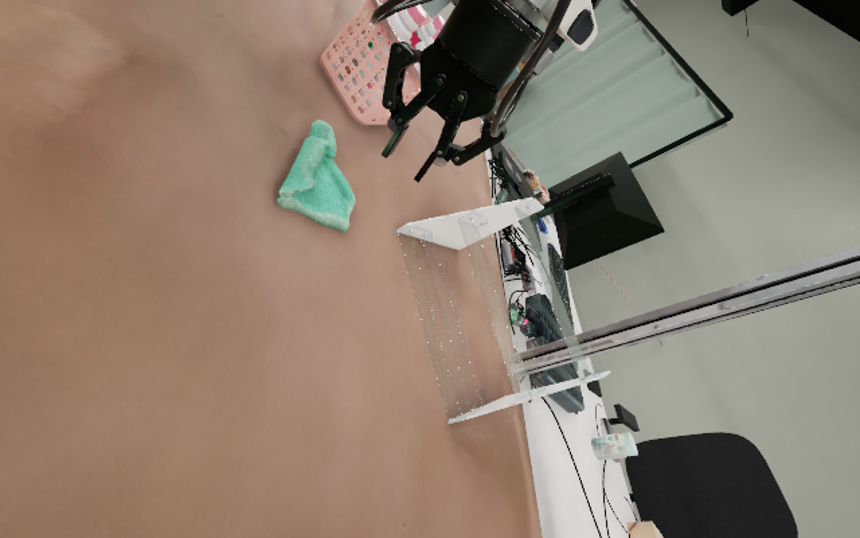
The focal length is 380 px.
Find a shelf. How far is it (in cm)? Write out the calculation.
Position in the image: (538, 238)
Edge pixels: (478, 208), (530, 400)
Span in the image = √((530 − 478)² + (400 − 208)²) = 199 px
Physical span ≈ 35.6 cm
Depth = focal length × physical span / span in the image = 380 × 35.6 / 199 = 68.0 cm
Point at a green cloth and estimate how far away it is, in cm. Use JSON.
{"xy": [325, 206], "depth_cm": 53.4}
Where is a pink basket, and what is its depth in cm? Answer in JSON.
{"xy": [347, 100], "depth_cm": 70.9}
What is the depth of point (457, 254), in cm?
87.4
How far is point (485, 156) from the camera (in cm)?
141.6
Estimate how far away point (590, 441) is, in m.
1.11
